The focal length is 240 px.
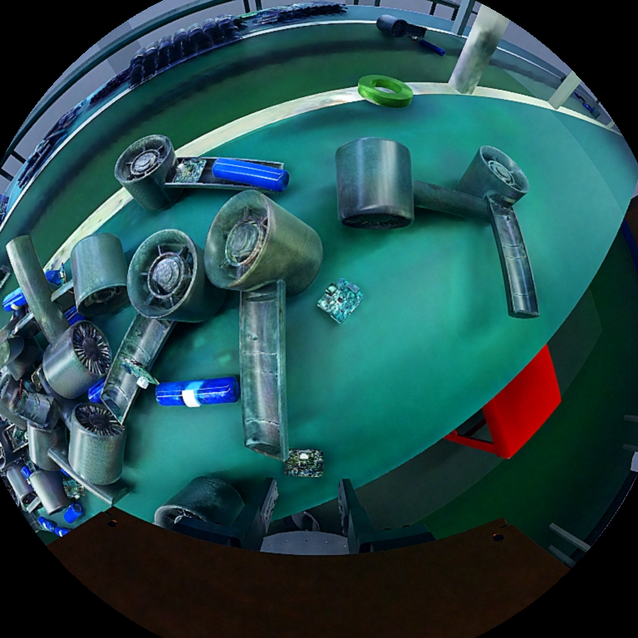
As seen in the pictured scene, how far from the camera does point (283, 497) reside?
148 millimetres

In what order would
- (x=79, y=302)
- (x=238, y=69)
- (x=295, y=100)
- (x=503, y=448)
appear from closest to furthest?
(x=79, y=302), (x=295, y=100), (x=238, y=69), (x=503, y=448)

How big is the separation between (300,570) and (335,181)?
23.6cm

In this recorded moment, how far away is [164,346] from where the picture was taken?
16.4cm

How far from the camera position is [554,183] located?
195 millimetres

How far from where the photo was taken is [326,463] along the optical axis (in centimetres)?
15.3

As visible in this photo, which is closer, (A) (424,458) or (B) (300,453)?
(B) (300,453)

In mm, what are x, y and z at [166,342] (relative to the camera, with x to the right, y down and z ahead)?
(-118, 18, 164)

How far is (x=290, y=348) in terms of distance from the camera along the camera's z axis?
164 millimetres

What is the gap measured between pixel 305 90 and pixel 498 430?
0.770 meters

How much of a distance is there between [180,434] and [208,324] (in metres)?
0.091

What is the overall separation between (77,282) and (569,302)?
0.460 m

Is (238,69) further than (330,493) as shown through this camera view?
Yes

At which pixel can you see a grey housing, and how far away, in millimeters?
(164, 283), 122 millimeters

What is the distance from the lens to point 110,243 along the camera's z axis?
136 millimetres

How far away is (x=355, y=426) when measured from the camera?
15.7 cm

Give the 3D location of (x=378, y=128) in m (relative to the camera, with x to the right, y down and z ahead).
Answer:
(0.062, -0.197, 0.195)

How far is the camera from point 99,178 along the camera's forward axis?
19.5 centimetres

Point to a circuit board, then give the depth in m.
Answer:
(295, 462), 0.149 m
